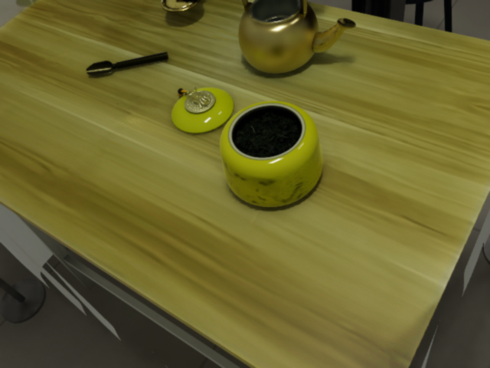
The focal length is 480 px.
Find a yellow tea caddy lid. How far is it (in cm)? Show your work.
Location: (187, 115)
Edge pixels: (172, 110), (233, 110)
Span in pixels = 233 − 172 = 61 px
Physical span ≈ 9.7 cm
Depth = focal length × physical span / span in pixels = 480 × 9.7 / 61 = 76.3 cm
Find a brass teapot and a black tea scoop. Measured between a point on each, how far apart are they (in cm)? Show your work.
Brass teapot: at (290, 42), depth ≈ 71.7 cm
Black tea scoop: at (93, 70), depth ≈ 85.0 cm
Offset across the image ≈ 33.9 cm
Depth offset = 85.0 − 71.7 = 13.3 cm
Total distance = √(offset across the image² + depth offset²) = √(33.9² + 13.3²) = 36.4 cm
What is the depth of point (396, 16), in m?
1.19
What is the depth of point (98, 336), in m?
1.35
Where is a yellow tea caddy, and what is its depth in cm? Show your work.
Location: (250, 179)
Edge pixels: (260, 102), (281, 206)
Span in pixels = √((281 − 260)² + (206 − 102)²) = 106 px
Physical span ≈ 13.7 cm
Depth = focal length × physical span / span in pixels = 480 × 13.7 / 106 = 62.0 cm
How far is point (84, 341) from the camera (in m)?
1.35
